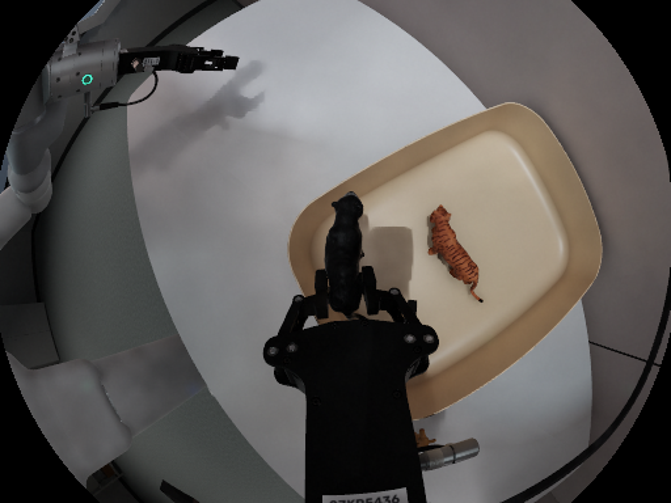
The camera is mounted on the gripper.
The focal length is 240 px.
| shallower of the black panther toy located at column 340, row 266 and the orange tiger toy located at column 464, row 265 | The black panther toy. |
| the spot at column 370, row 49 vs the spot at column 311, row 457 closest | The spot at column 311, row 457. |
| distance camera to the spot at column 340, row 63 | 29.8 centimeters. |
| camera distance the spot at column 471, row 151 minus the spot at column 347, row 419 | 18.5 centimeters. |
| the spot at column 261, row 317 distance from lens | 29.5 centimeters. |
| the spot at column 203, row 308 range from camera | 30.7 centimeters. |
